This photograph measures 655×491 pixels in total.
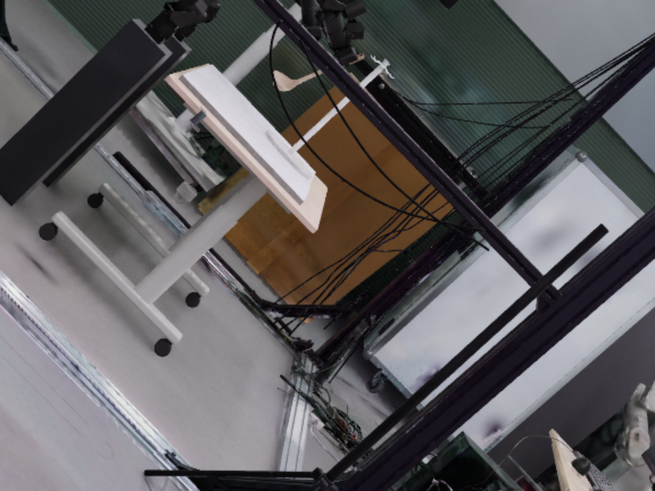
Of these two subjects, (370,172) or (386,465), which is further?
(370,172)

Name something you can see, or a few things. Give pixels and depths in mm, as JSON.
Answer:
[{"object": "white utensil stand", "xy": [275, 142], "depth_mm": 4374}]

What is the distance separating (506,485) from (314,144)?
1856mm

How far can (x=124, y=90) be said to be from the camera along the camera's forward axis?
400.4 centimetres

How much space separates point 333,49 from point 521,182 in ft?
4.44

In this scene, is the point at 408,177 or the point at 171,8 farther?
the point at 408,177

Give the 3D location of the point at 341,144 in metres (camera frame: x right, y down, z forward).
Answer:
(0.063, -0.443, 6.135)

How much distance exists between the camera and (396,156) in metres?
6.14

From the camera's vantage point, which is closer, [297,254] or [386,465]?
[386,465]

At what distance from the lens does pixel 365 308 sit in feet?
18.13

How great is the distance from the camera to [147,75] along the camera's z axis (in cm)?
406.0

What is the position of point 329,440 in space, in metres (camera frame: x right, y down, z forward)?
(0.006, 0.697, 4.979)

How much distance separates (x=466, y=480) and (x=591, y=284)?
1.85 metres

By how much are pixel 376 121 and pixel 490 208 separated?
2184 mm

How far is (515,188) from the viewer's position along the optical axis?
5391 millimetres

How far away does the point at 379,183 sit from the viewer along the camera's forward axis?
613.7 centimetres

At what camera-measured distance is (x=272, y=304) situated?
5526 millimetres

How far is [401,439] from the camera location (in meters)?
3.40
